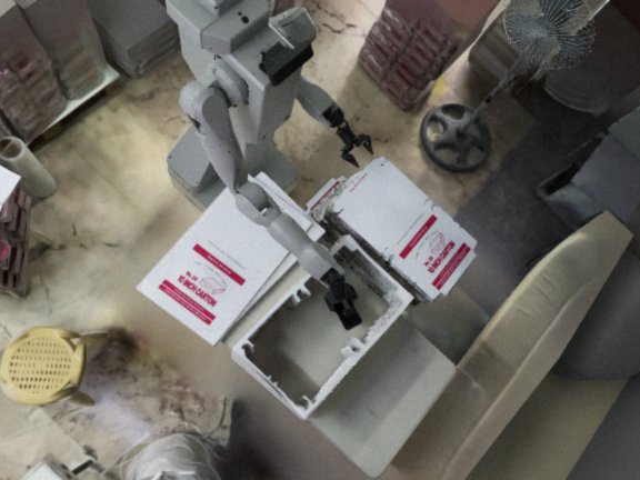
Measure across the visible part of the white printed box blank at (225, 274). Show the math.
Real size ≈ 34.4 cm
Opposite edges: (185, 238), (248, 295)
Apparent size = sqrt((248 - 185)^2 + (295 - 238)^2) = 85 px
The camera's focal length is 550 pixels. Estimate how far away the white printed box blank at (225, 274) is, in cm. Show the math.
Depth = focal length * real size / apparent size = 550 * 34.4 / 85 = 222.6 cm
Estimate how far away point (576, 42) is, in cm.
228.6
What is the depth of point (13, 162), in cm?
239.8
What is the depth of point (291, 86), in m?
1.859
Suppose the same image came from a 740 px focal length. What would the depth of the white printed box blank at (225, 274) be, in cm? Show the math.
Depth = focal length * real size / apparent size = 740 * 34.4 / 85 = 299.5 cm
